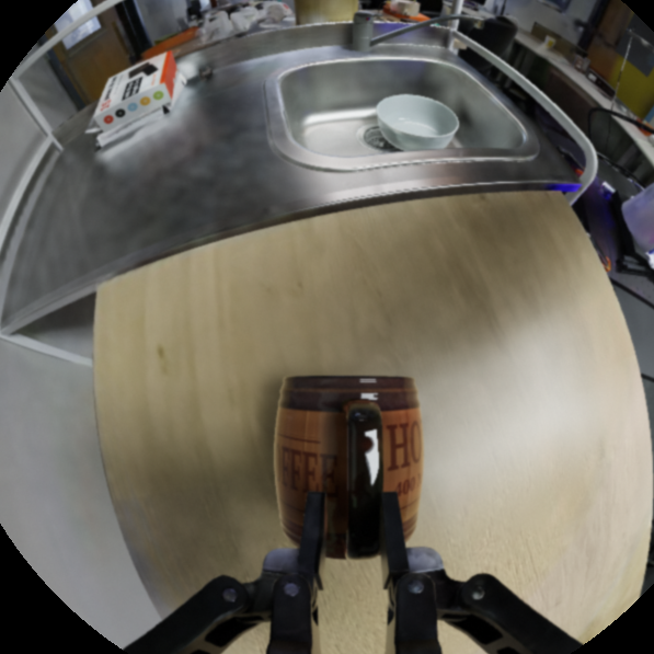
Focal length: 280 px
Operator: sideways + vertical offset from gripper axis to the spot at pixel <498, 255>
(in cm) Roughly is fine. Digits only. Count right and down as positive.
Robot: [16, -9]
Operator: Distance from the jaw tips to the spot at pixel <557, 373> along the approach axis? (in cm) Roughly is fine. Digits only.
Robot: 13
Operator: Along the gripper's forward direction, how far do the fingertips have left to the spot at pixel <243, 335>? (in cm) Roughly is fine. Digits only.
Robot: 15
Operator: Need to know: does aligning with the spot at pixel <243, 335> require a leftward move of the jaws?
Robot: Yes.
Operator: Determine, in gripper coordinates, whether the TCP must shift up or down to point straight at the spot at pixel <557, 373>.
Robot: down
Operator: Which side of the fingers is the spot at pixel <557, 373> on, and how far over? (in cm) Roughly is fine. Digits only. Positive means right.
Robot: 21
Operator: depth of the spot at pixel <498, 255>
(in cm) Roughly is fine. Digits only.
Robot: 27
